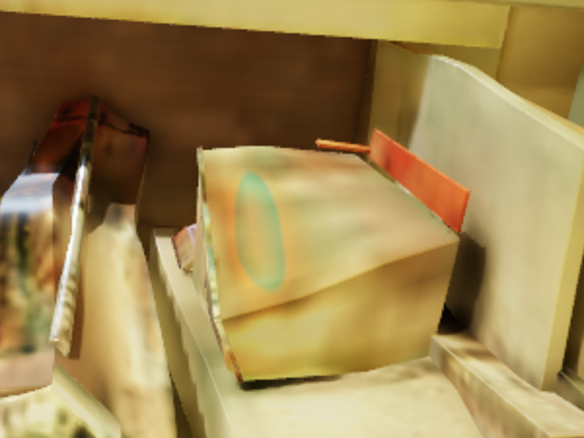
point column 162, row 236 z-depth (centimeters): 39.7
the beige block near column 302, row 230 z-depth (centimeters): 30.2
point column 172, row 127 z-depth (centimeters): 47.0
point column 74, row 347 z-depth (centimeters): 24.0
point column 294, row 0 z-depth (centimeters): 32.9
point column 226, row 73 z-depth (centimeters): 46.4
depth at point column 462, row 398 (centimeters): 28.4
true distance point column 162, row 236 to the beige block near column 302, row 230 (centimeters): 11.9
